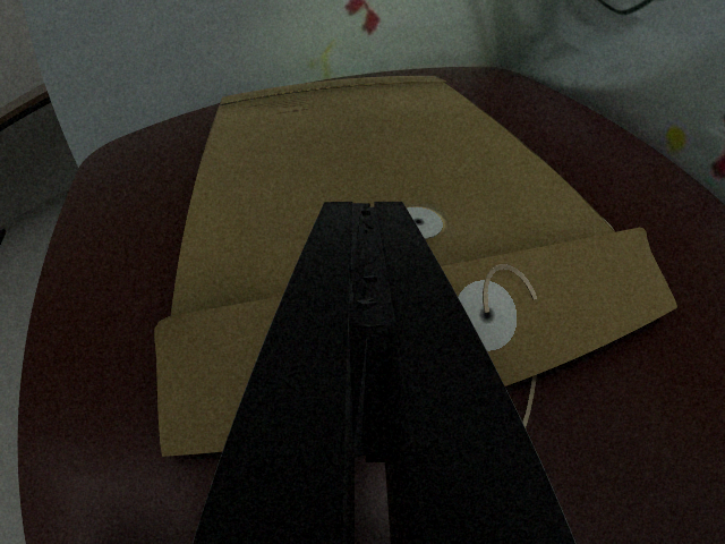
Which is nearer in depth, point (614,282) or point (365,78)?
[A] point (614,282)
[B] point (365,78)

A

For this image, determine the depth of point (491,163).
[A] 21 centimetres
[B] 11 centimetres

A

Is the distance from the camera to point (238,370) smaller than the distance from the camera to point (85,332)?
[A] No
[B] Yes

B

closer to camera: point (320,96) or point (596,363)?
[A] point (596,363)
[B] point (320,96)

A

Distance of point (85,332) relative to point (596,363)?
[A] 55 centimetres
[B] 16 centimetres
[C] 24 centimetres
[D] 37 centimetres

C

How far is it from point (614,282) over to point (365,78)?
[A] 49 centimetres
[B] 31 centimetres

B

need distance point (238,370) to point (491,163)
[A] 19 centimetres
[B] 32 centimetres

A

